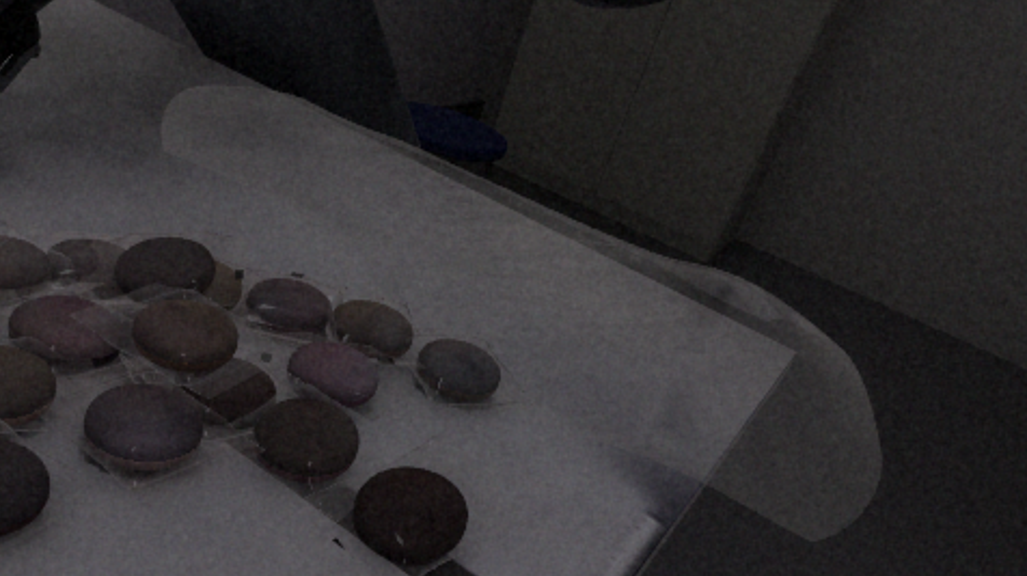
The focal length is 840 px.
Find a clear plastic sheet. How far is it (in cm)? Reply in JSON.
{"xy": [523, 272], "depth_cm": 58.0}
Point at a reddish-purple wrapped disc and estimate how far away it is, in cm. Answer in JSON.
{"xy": [37, 322], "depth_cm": 36.0}
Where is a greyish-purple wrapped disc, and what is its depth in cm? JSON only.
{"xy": [167, 428], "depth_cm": 32.6}
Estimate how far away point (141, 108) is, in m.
0.67
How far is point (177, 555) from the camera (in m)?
0.30
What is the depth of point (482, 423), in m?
0.43
